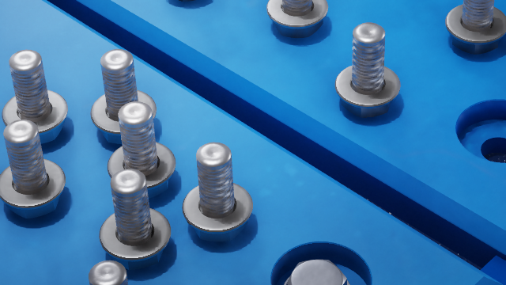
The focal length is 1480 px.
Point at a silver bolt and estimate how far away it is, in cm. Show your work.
Pixel: (26, 90)
Endpoints: (23, 49), (36, 121)
Span in the image = √((36 - 23)² + (121 - 49)²) = 73 px
True span ≈ 3.8 cm
Distance = focal length × true span / span in the image = 1480 × 3.8 / 73 = 77.0 cm
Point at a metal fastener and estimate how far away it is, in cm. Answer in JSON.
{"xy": [107, 239], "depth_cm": 67.5}
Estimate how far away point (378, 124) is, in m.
0.742
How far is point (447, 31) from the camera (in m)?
0.792
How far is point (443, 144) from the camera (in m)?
0.730
